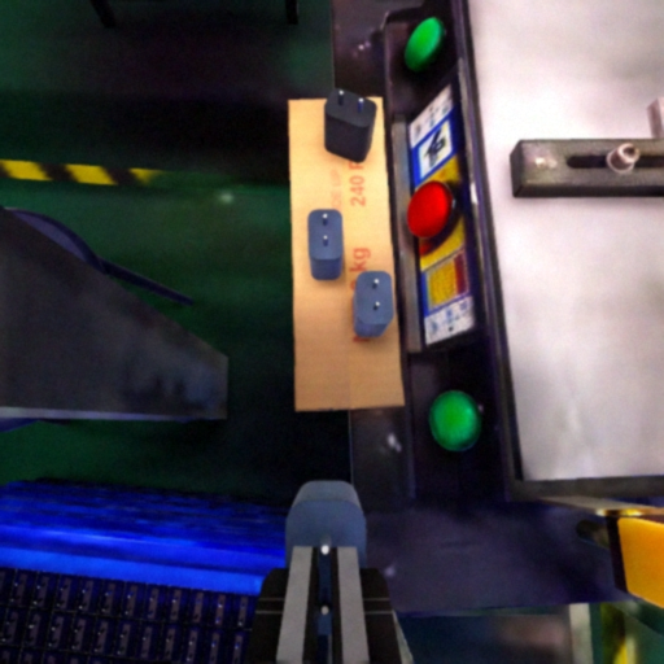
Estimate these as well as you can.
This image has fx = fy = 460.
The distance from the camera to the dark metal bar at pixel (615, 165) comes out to 0.268 m.
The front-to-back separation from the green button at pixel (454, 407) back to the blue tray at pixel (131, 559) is 0.198 m.
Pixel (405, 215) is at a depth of 0.358 m.
